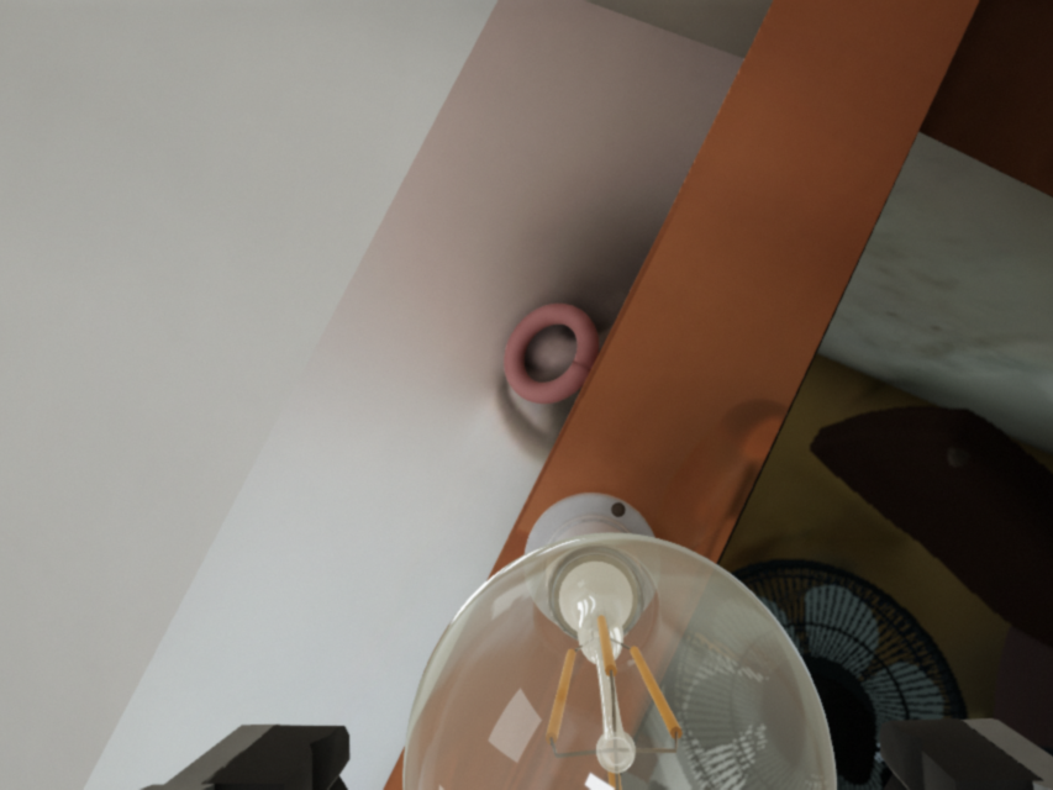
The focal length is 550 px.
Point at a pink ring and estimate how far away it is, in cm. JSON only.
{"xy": [553, 388], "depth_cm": 29.8}
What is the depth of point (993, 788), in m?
0.062
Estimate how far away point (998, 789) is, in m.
0.062
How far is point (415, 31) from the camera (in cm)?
35.5
